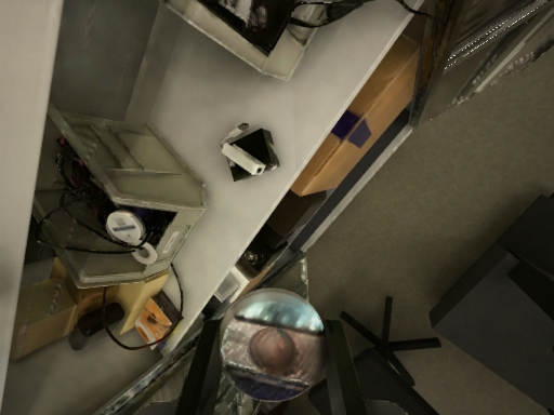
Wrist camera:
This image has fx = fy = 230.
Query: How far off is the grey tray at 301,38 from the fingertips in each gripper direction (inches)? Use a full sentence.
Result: Reaching the grey tray at 301,38 means the fingers travel 1.2 inches right, 5.9 inches up and 11.1 inches forward.
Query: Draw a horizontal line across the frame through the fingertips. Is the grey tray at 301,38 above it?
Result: Yes.
